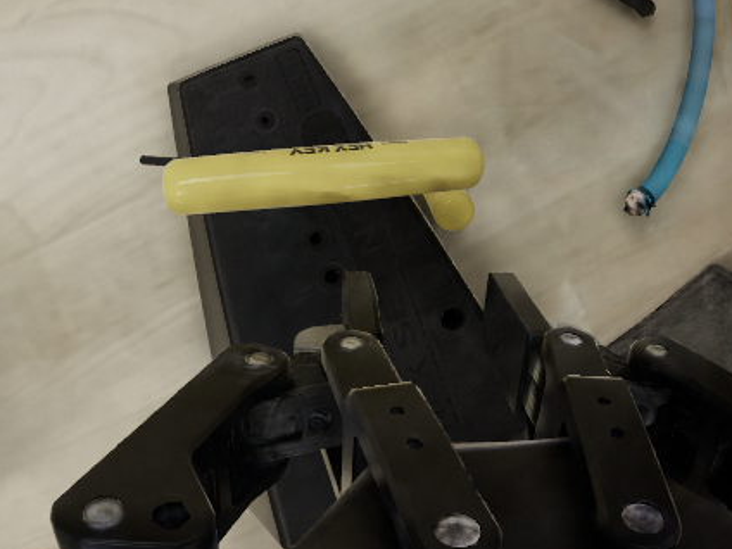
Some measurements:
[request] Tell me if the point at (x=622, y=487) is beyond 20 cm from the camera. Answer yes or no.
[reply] no
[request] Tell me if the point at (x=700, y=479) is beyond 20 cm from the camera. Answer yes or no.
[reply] no
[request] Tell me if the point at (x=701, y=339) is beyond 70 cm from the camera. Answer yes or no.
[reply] no
